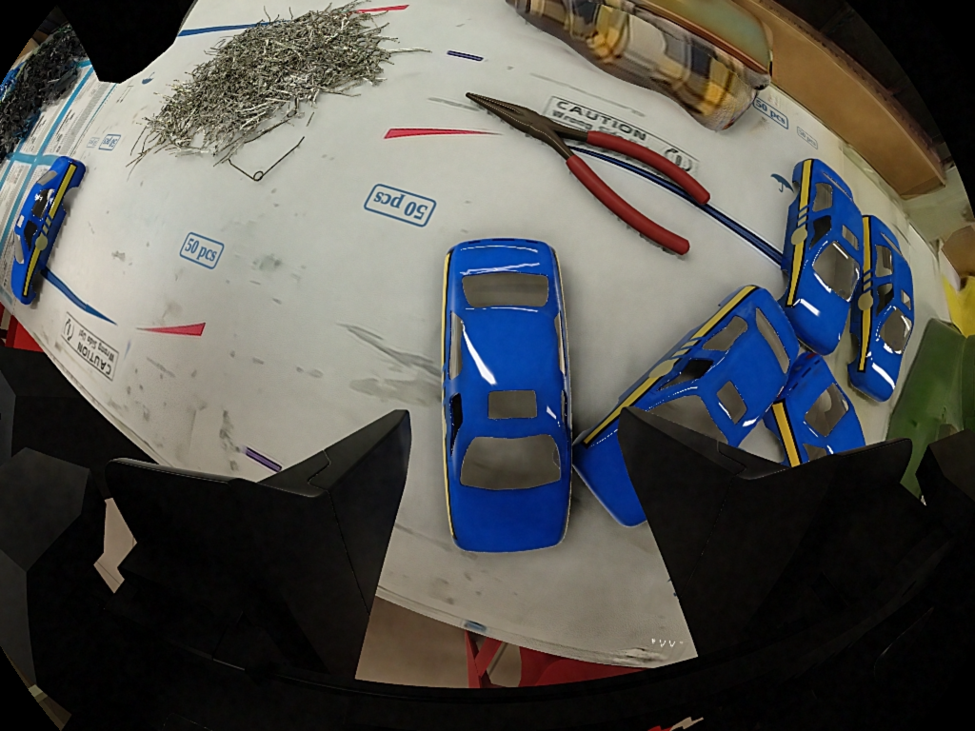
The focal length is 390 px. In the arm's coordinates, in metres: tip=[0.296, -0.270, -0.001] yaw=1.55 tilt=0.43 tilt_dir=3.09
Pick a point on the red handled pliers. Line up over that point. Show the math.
Red handled pliers: at (589, 180)
Spot straight below the gripper: (511, 422)
Gap right in the image ≈ 0.043 m
Gap up in the image ≈ 0.110 m
Image right, in the arm's axes = (cos(yaw), sin(yaw)) = (cos(1.55), sin(1.55)) = (0.021, 1.000)
Image up, in the arm's axes = (-sin(yaw), cos(yaw)) = (-1.000, 0.021)
Move = gap right × image right + gap up × image up = 0.043 × (0.021, 1.000) + 0.110 × (-1.000, 0.021) = (-0.109, 0.045) m
Target = tip + move = (0.296, -0.270) + (-0.109, 0.045) = (0.187, -0.225) m
Distance to move = √((-0.109)² + 0.045²) = 0.118 m
Lined up before moving (within 0.02 m)? 0.118 ≥ 0.02, so no
